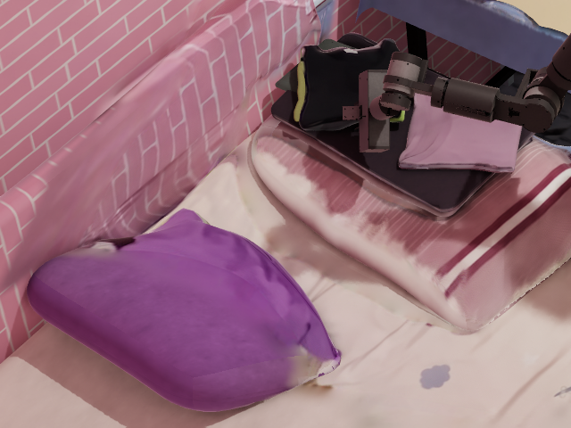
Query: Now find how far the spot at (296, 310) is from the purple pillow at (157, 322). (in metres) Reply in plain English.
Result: The distance is about 0.28 meters.
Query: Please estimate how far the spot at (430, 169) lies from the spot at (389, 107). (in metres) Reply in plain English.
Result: Looks like 0.25 meters.
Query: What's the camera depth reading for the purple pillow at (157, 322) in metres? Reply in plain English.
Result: Looks like 4.13 meters.
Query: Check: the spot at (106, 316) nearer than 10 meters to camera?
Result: yes
